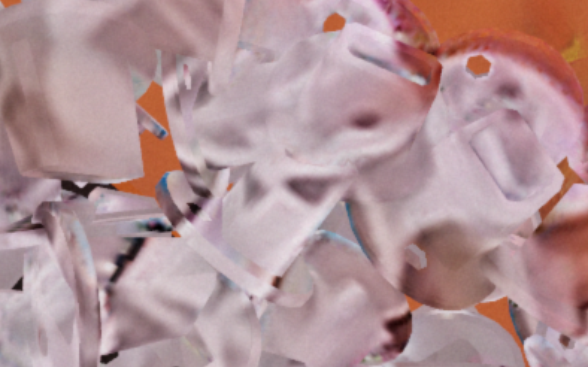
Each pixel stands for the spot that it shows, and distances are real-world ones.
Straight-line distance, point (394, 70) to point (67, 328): 6.6 cm.
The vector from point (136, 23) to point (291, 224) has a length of 4.1 cm.
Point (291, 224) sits 13.7 cm from the camera.
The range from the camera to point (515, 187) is 14.4 cm.
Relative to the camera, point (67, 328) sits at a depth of 12.8 cm.
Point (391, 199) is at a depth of 14.3 cm.
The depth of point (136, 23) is 13.1 cm.
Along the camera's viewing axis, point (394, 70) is 13.8 cm out.
